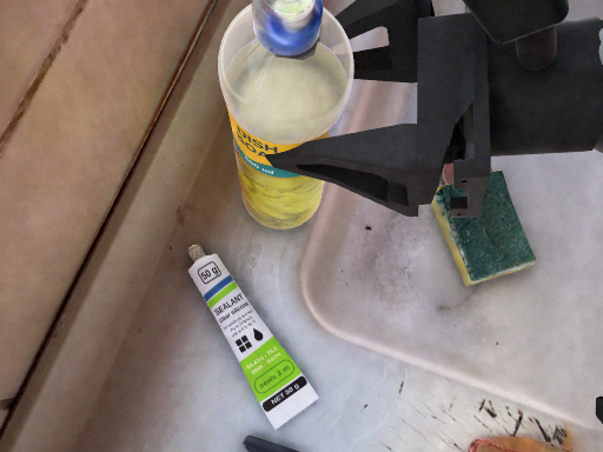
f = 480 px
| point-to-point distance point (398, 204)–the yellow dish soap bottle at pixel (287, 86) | 82 mm. |
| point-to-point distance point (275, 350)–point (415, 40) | 222 mm. |
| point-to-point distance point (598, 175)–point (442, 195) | 191 mm. |
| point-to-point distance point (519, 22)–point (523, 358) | 409 mm. |
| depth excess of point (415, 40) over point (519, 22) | 90 mm. |
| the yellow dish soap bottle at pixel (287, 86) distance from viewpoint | 189 mm. |
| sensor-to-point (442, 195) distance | 482 mm. |
